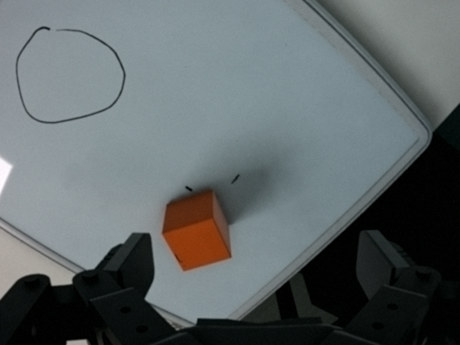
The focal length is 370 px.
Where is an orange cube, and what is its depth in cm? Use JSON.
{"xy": [189, 243], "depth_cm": 32.3}
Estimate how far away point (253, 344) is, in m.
0.075
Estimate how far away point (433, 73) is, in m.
0.337
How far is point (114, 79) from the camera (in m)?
0.298
